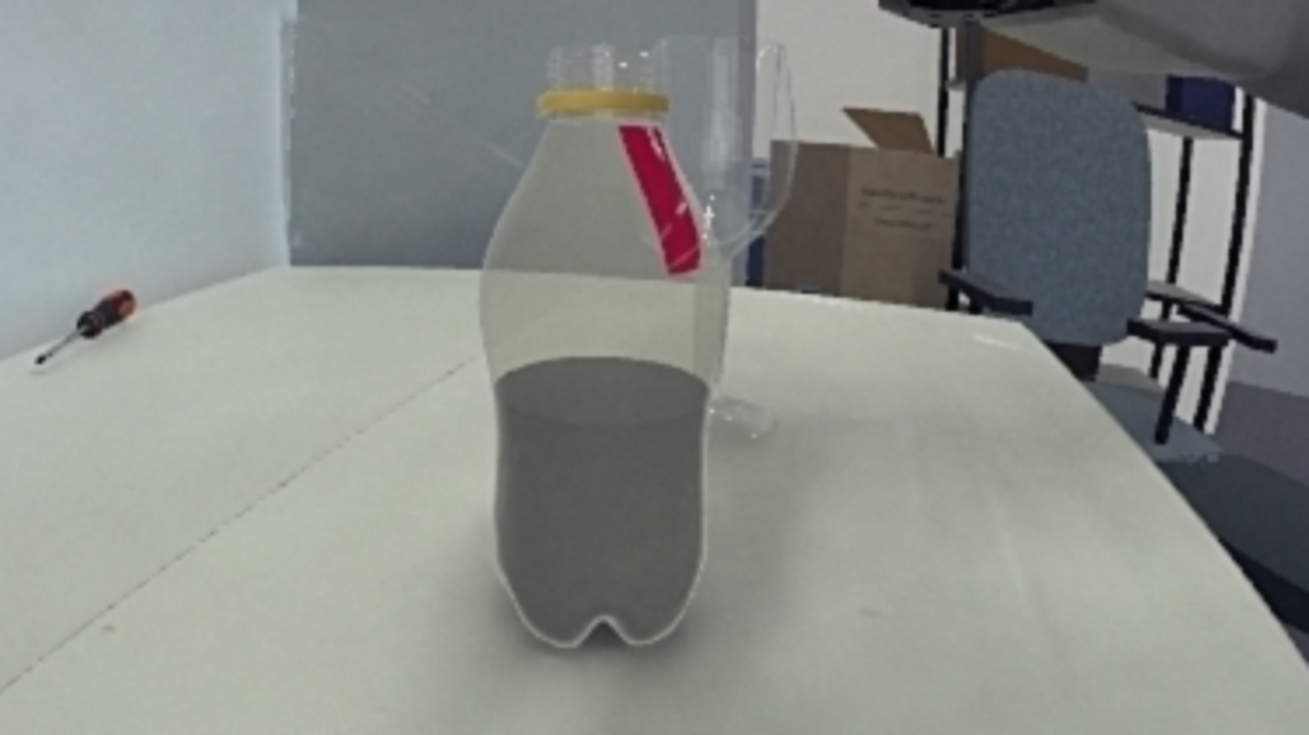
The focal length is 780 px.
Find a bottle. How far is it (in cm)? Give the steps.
Position in the image: (575, 351)
Edge pixels: (483, 344), (724, 344)
Size in pixels = 724 − 483 = 241 px
Real size ≈ 5.6 cm
Depth = focal length × real size ÷ size in pixels = 780 × 5.6 ÷ 241 = 18.1 cm
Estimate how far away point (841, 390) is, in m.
0.420
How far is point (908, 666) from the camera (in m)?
0.197
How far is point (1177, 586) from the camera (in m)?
0.222
